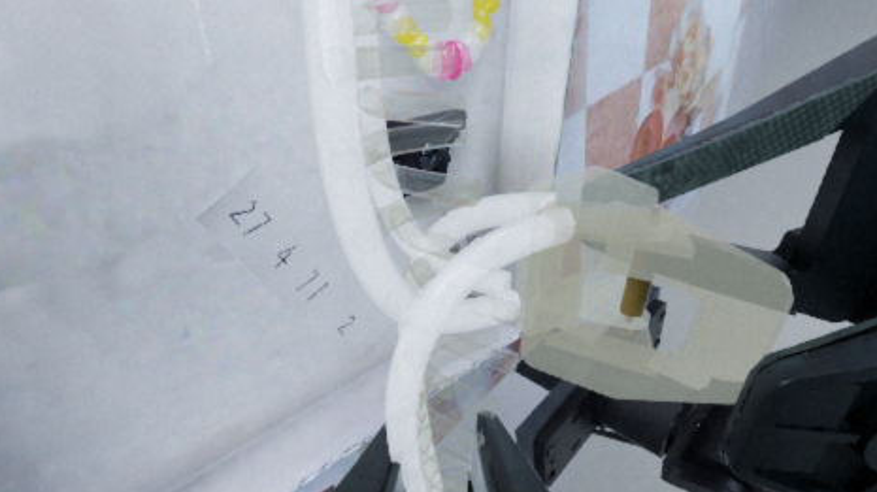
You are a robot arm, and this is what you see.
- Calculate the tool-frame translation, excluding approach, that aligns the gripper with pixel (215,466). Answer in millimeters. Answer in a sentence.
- To line the gripper up with pixel (215,466) in its own frame, it should move 79 mm left and 51 mm down.
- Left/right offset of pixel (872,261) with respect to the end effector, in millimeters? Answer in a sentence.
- Measured sideways from the fingers, the position of pixel (872,261) is 104 mm right.
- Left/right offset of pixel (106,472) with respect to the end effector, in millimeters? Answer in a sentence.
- Measured sideways from the fingers, the position of pixel (106,472) is 97 mm left.
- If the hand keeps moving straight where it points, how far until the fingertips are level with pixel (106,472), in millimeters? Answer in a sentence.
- The remaining forward travel before the fingers are even with pixel (106,472) is 17 mm.
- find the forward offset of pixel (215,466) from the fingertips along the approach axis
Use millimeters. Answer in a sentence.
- The forward distance from the fingertips along the gripper's axis to pixel (215,466) is 36 mm.
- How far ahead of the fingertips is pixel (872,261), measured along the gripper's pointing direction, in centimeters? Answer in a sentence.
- Counting only the direction the gripper points, pixel (872,261) is ahead of the jaw tips by 2.6 cm.
